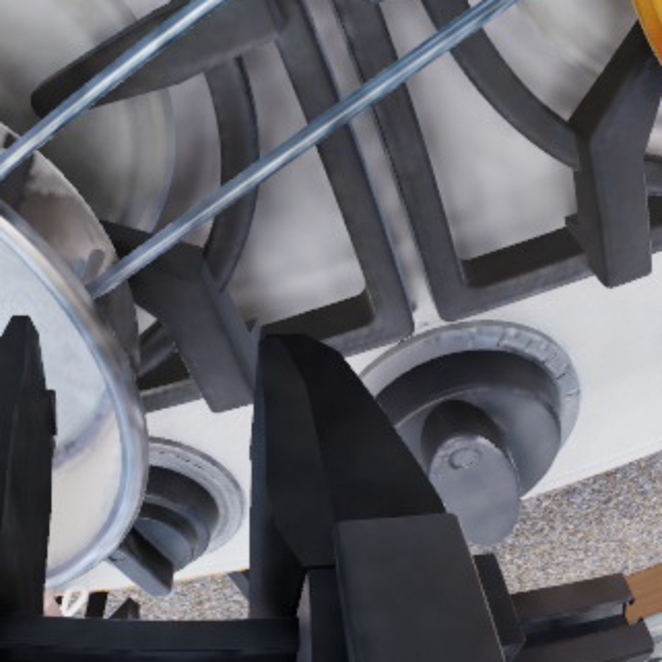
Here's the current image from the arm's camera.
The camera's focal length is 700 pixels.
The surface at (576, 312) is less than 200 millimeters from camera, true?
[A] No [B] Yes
[B] Yes
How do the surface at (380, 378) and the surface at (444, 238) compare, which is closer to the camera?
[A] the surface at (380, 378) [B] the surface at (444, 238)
[B] the surface at (444, 238)
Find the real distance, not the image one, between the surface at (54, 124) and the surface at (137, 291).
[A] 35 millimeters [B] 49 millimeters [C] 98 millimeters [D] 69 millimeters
[B] 49 millimeters
